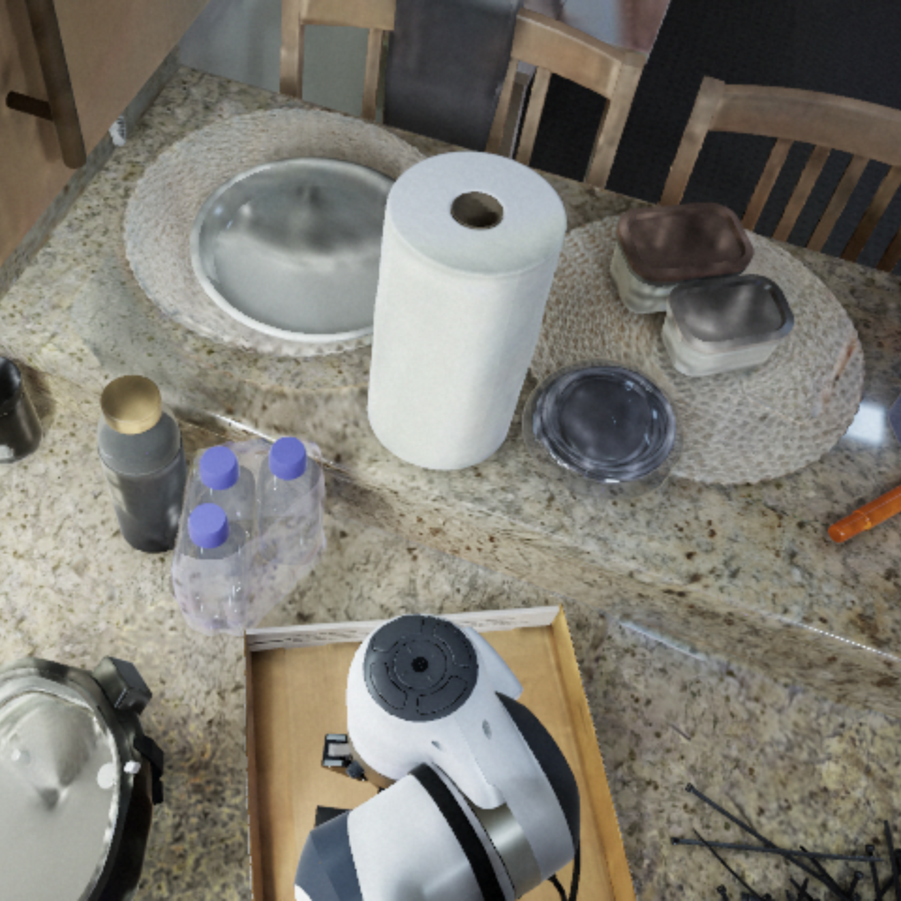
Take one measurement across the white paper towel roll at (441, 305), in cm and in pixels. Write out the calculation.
True span ≈ 14.8 cm
Endpoints: (377, 289), (540, 331)
Span in the image = √((540 - 377)² + (331 - 289)²) = 168 px
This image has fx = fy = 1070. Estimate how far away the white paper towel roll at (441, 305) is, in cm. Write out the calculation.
Depth = focal length · true span / span in the image = 1070 · 14.8 / 168 = 94.3 cm
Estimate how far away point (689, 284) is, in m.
1.13
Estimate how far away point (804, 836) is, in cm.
100.4
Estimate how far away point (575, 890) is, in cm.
81.9
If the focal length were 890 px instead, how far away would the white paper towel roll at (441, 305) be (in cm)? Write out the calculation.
Depth = focal length · true span / span in the image = 890 · 14.8 / 168 = 78.4 cm
